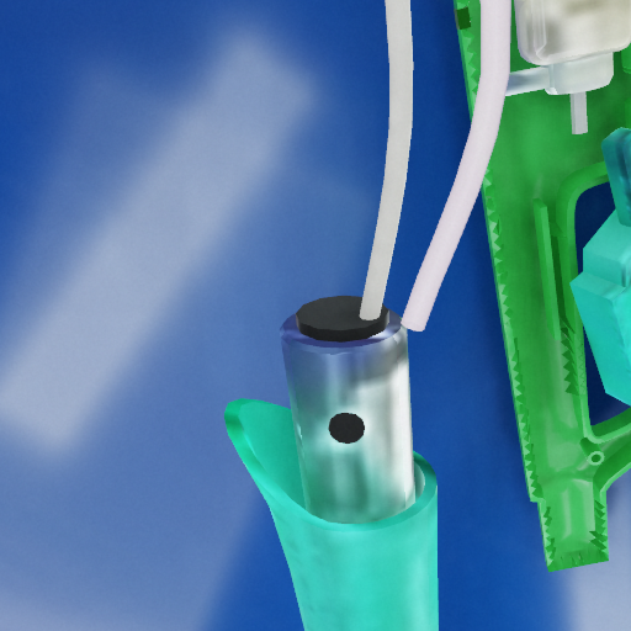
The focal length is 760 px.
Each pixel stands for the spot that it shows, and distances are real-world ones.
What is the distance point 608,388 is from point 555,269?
23mm

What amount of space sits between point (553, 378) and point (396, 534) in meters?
0.074

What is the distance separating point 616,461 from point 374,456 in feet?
0.277

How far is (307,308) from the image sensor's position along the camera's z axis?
6.3 centimetres

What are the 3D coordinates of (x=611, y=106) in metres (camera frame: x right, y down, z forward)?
(0.044, -0.031, 0.112)

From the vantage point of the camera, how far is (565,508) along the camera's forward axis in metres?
0.136

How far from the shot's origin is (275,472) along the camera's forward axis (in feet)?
0.236

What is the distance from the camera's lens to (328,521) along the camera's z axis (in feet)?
0.215

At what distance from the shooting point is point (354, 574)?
6.4 centimetres

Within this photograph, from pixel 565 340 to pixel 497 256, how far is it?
0.021 m

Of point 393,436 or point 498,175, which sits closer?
point 393,436

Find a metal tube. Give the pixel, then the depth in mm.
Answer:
[343,365], 58 mm

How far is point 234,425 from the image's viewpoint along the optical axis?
0.225 ft

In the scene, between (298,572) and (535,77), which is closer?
(298,572)

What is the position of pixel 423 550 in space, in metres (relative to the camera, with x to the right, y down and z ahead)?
(0.010, 0.021, 0.066)

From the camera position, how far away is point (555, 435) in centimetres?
13.2

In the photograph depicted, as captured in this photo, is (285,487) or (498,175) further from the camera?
(498,175)

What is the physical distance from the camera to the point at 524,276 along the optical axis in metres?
0.122
